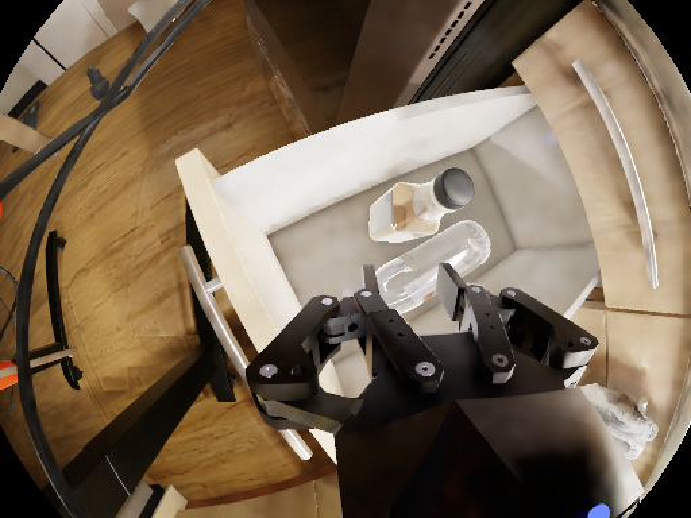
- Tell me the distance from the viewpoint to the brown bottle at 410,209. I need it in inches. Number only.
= 11.2
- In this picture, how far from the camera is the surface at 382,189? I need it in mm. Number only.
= 436
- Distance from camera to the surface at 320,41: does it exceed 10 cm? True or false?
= true
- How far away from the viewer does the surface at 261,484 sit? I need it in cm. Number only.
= 76.7
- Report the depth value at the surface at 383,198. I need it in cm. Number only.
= 34.7
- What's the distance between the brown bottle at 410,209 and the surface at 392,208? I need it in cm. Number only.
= 3.5
